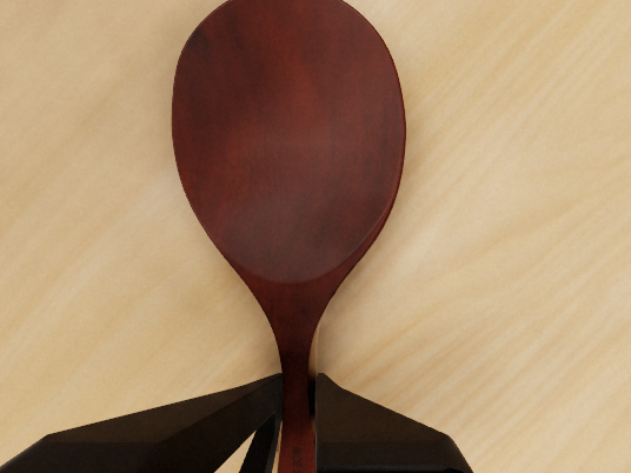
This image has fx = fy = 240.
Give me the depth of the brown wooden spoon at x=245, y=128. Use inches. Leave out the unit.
3.2
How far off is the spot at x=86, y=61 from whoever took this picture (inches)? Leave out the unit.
3.5
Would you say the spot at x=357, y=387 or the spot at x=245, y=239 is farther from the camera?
spot at x=357, y=387
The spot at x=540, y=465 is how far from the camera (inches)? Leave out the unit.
4.4
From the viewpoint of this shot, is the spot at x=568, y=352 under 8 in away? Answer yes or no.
Yes
